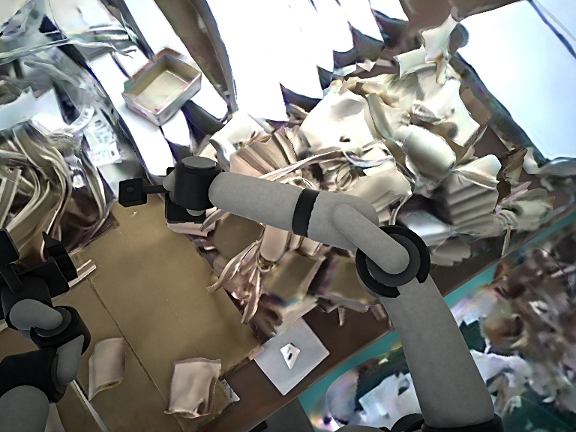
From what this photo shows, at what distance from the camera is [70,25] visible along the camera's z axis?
38.43 inches

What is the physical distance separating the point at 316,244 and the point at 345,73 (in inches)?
23.71

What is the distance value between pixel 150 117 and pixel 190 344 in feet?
1.48

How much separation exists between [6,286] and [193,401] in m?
0.34

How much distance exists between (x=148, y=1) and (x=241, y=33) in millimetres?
224

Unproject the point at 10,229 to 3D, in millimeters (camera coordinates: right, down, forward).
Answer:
(-471, 22, 780)

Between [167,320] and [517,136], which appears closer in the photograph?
[167,320]

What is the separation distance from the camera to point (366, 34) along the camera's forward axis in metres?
1.17

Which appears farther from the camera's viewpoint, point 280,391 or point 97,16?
point 97,16

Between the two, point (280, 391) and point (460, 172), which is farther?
point (280, 391)

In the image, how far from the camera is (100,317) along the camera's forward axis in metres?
0.85

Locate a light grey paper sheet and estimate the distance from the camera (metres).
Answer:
(273, 358), 0.898 metres

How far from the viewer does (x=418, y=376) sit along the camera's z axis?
1.711 feet

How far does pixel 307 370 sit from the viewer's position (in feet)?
2.96

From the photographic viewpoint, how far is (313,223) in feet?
1.89

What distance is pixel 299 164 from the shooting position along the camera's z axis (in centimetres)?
75.4

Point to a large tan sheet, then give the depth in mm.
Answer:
(148, 320), 864 mm

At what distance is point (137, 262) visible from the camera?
0.90m

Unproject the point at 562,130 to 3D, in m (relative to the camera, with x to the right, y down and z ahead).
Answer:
(0.703, -0.218, 1.178)
